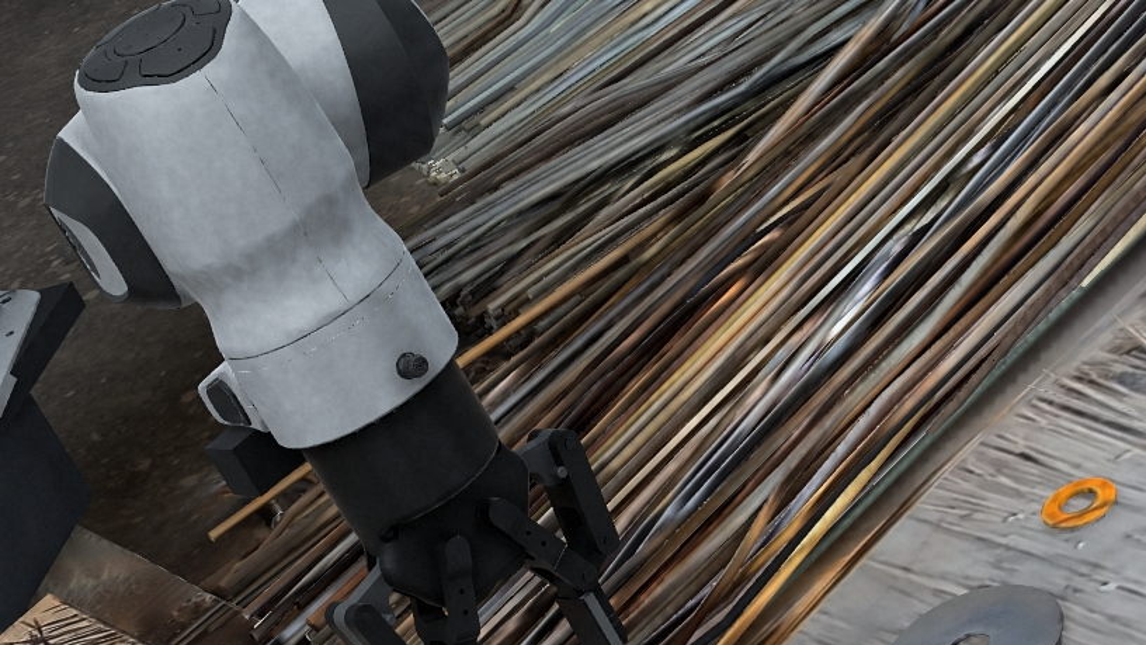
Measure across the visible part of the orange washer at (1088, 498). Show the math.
Physical size ≈ 3.9 cm
Edge pixels: (1043, 521), (1113, 486)
Size in pixels = √((1113 − 1043)² + (521 − 486)²) = 78 px
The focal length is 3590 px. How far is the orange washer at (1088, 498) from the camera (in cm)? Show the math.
Distance = focal length × physical size / size in pixels = 3590 × 3.9 / 78 = 179.5 cm
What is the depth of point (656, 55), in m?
2.49
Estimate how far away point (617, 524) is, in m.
1.81
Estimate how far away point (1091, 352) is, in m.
1.92
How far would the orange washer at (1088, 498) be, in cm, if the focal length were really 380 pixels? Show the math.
Distance = focal length × physical size / size in pixels = 380 × 3.9 / 78 = 19.0 cm
